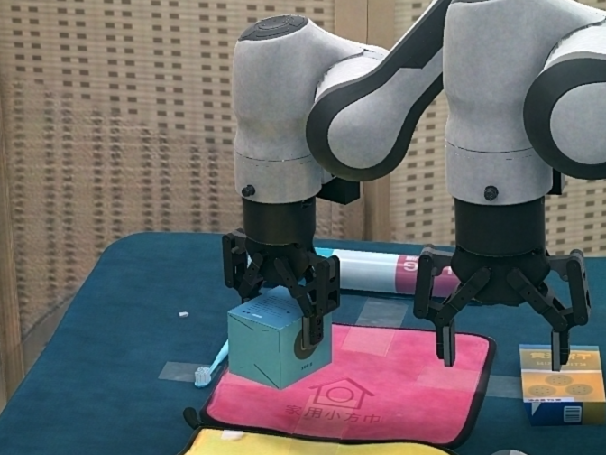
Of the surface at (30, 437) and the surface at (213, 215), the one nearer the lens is the surface at (30, 437).
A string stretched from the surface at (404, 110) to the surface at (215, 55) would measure 0.80 m.
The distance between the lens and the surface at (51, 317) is 3.51 m.
